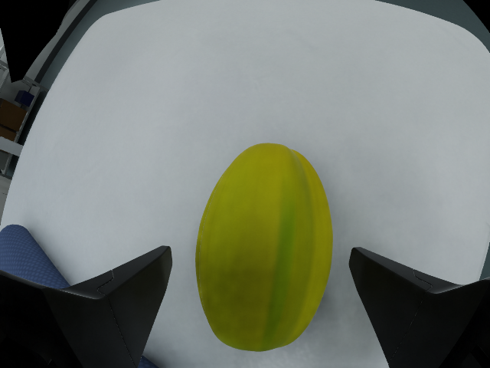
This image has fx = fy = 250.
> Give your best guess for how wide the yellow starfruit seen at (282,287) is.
about 5.7 centimeters
